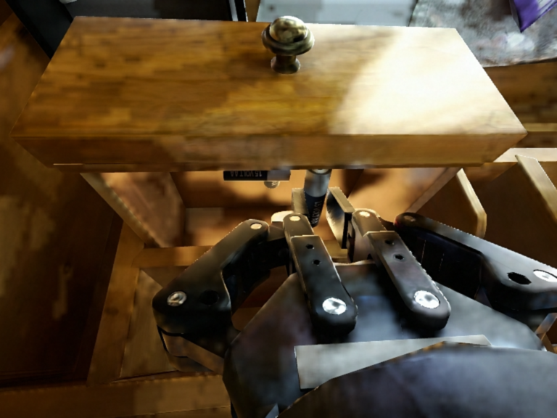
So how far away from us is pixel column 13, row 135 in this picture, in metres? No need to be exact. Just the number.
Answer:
0.10
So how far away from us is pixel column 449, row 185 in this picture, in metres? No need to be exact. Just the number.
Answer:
0.26
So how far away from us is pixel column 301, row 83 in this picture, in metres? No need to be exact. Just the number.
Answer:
0.12
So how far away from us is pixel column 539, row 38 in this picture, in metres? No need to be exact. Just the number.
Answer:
0.32
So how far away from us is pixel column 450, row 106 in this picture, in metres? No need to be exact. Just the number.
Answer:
0.12
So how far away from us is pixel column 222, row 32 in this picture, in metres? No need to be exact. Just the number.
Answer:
0.13
